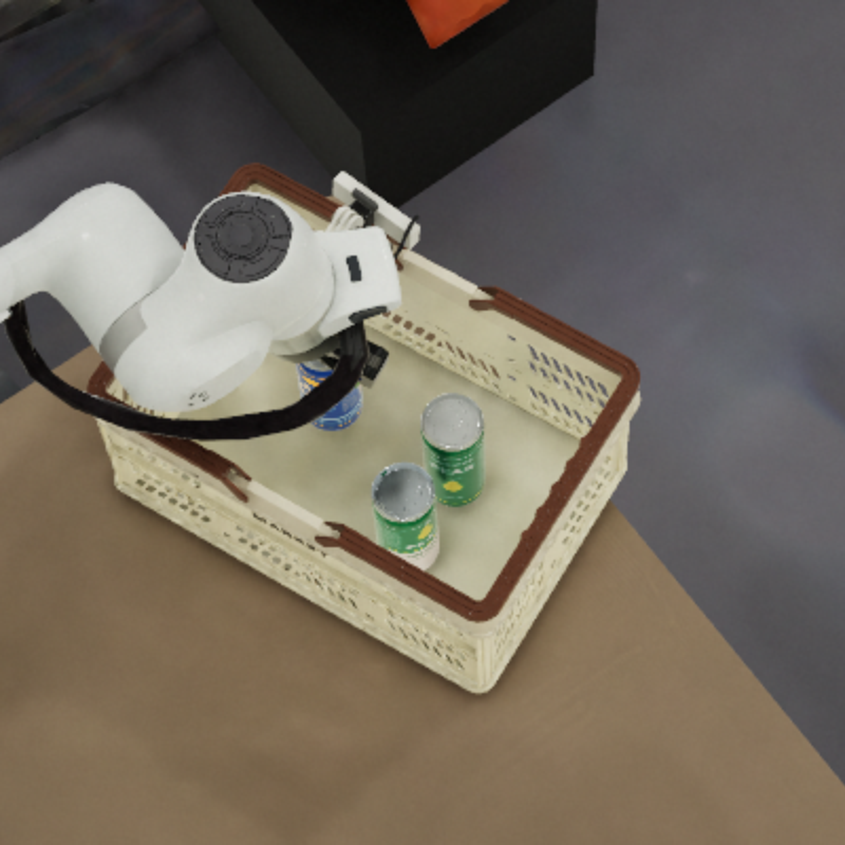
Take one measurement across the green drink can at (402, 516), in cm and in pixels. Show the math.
Real size ≈ 5.2 cm
Endpoints: (373, 519), (437, 514)
Apparent size = √((437 - 373)² + (519 - 514)²) = 64 px
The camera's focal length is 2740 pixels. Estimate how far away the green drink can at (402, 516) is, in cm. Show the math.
Depth = focal length · real size / apparent size = 2740 · 5.2 / 64 = 222.6 cm
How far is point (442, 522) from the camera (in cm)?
237.3
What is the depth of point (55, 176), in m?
3.545
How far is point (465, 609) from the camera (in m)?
2.130
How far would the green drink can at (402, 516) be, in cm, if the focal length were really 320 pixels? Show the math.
Depth = focal length · real size / apparent size = 320 · 5.2 / 64 = 26.0 cm
